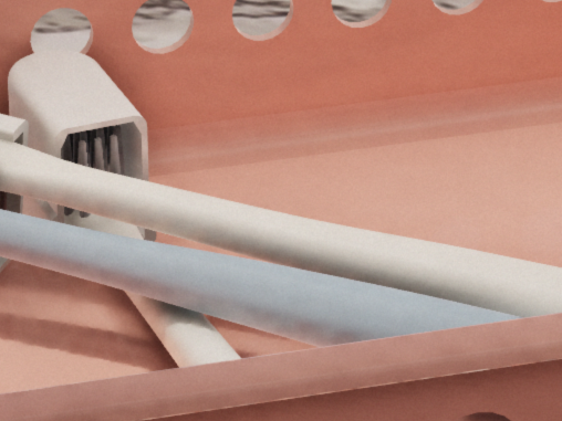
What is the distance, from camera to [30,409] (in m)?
0.35

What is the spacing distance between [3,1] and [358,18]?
83mm

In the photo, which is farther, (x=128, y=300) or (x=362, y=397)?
(x=128, y=300)

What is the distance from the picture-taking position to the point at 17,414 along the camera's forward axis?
355 mm

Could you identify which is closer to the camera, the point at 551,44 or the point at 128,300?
the point at 128,300

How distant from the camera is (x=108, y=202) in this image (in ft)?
1.75

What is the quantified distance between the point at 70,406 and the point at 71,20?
0.27 m

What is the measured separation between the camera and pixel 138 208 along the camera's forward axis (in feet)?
1.74

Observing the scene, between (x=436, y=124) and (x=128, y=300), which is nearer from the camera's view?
(x=128, y=300)

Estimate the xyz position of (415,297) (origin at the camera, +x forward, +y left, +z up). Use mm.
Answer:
(508, -17, -11)

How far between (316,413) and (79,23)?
0.864ft

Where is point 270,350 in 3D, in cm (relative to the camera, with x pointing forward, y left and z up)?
(52.8, 0.1, -1.9)

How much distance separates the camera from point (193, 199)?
0.53 metres

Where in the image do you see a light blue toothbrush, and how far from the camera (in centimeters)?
(253,292), 51.3 centimeters

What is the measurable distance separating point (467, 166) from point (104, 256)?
75 millimetres

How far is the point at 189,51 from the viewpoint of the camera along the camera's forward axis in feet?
1.87

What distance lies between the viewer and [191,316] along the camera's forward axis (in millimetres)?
520

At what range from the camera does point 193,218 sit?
52.8cm
